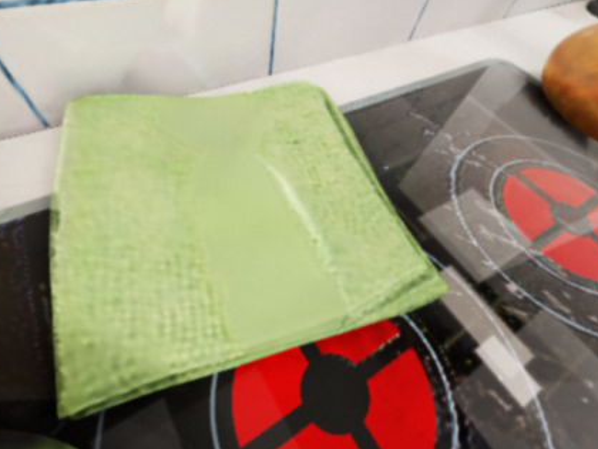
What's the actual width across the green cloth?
Close to 101 mm.
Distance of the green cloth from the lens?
77 mm.
